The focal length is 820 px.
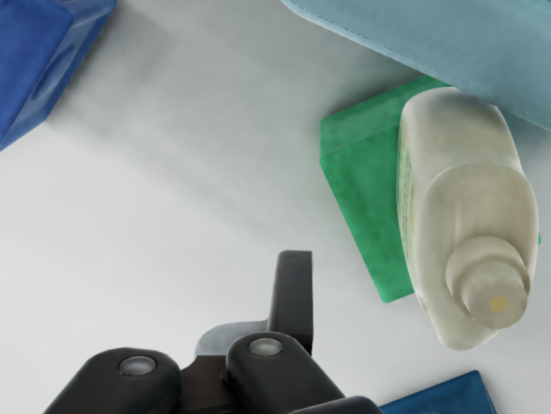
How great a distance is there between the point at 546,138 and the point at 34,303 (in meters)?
0.210

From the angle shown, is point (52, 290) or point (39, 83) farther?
point (52, 290)

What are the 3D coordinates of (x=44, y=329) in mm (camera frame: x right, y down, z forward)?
(-94, 50, 335)

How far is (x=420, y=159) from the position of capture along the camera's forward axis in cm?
19.7

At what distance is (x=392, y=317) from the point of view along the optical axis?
0.325 meters

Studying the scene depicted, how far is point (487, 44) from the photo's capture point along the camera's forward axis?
191 millimetres

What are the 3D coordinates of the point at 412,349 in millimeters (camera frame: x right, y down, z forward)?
(56, 58, 329)

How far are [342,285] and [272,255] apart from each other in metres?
0.030

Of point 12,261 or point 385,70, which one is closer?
point 385,70

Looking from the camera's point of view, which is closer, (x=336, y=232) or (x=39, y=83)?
(x=39, y=83)

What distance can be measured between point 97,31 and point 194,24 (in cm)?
3.4

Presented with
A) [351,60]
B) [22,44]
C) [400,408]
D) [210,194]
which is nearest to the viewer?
[22,44]

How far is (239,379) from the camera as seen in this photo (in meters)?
0.114

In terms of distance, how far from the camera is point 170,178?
12.22 inches

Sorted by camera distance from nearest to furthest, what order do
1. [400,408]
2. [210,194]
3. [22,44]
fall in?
[22,44] → [210,194] → [400,408]

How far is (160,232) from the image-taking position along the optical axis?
31.8cm

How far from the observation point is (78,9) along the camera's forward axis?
24.7 centimetres

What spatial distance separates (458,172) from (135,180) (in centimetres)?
16.3

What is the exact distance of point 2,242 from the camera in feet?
1.060

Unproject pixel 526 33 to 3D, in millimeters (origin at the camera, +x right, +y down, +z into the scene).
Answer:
(59, -41, 190)

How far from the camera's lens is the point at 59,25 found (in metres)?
0.239

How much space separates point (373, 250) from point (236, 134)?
7.6 cm

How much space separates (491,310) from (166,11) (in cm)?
17.5
